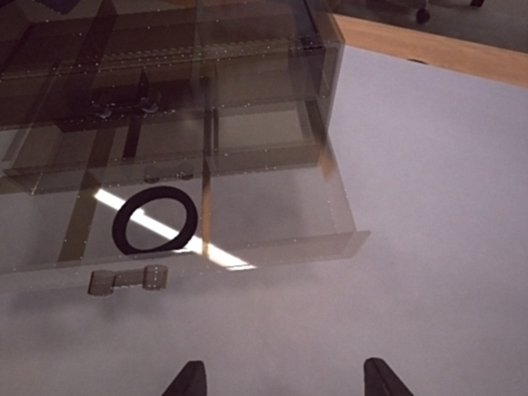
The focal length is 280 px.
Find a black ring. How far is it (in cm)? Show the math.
Pixel: (189, 205)
Edges: (113, 223), (197, 214)
Size in the image = sqrt((197 - 113)**2 + (223 - 214)**2) = 84 px
True size ~ 4.7 cm
Depth = focal length * true size / size in the image = 280 * 4.7 / 84 = 15.7 cm
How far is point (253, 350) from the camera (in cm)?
16.4
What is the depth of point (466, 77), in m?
0.279
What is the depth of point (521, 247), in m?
0.188
